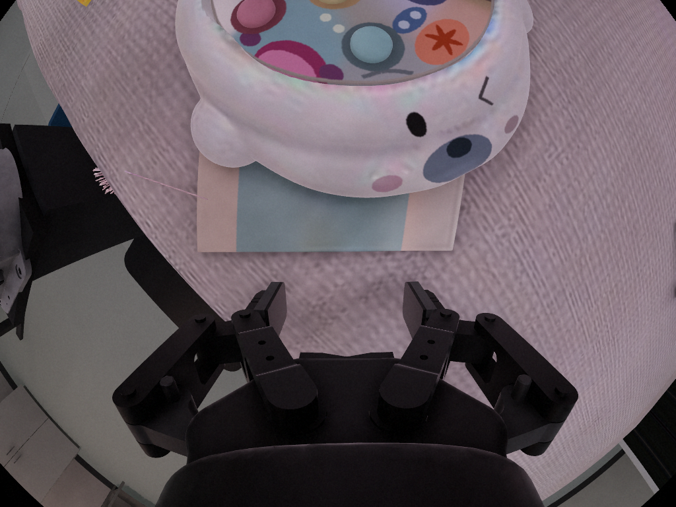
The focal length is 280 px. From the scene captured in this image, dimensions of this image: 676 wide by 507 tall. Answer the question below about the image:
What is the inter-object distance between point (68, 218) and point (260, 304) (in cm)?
29.4

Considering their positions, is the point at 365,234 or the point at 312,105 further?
the point at 365,234

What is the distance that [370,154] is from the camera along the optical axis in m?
0.124

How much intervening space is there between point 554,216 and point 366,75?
0.166 meters

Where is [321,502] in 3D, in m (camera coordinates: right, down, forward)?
(-0.002, 0.025, 0.020)

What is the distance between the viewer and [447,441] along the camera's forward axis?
5.1 centimetres

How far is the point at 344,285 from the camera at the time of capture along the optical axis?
0.178 metres

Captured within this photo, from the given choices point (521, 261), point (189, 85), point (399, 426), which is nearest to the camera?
point (399, 426)

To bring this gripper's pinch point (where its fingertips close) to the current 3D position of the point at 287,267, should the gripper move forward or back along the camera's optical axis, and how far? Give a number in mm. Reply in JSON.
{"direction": "forward", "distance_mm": 21}

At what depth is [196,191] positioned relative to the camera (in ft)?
0.538

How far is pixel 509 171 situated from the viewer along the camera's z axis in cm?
15.6

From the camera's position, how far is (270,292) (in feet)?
0.444

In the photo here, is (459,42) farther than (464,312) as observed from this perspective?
No

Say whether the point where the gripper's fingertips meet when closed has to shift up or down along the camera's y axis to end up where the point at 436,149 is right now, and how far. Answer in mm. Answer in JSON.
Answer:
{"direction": "up", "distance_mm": 74}

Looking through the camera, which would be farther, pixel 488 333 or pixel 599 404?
pixel 599 404

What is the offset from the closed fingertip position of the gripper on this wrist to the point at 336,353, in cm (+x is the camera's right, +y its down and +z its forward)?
(-0.5, 4.6, 3.7)

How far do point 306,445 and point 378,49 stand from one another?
12.3 centimetres

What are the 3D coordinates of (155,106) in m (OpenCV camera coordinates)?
(-0.126, -0.101, 0.148)

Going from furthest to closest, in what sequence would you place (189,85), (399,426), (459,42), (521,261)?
(521,261), (189,85), (459,42), (399,426)

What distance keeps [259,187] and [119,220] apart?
0.335 m

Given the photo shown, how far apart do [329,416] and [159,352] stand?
62 millimetres

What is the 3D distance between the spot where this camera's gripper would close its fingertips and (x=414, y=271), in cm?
5.1

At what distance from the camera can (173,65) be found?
0.459 feet

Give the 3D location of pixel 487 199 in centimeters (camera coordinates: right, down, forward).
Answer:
(9.6, -3.4, 16.1)

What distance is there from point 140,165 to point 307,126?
0.134m

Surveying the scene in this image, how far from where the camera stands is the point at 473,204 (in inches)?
6.40

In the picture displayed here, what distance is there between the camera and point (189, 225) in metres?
0.170
